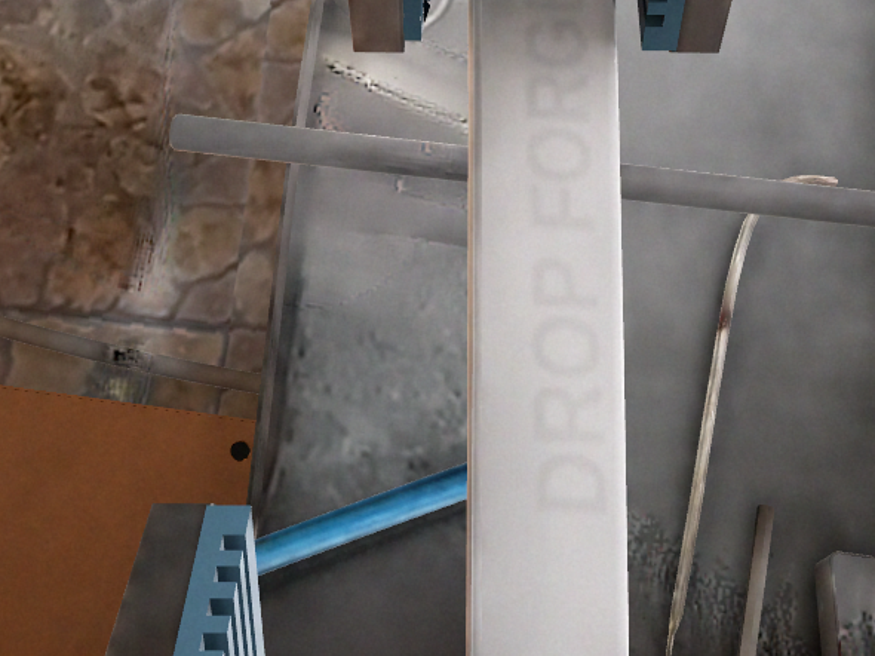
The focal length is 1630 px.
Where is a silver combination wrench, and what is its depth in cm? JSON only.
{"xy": [542, 302], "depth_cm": 18.0}
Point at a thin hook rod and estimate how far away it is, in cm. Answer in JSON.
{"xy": [699, 492], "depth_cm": 53.3}
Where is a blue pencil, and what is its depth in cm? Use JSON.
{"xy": [445, 487], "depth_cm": 51.0}
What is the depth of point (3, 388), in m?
1.02
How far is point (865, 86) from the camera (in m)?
0.60
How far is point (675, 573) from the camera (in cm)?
52.8
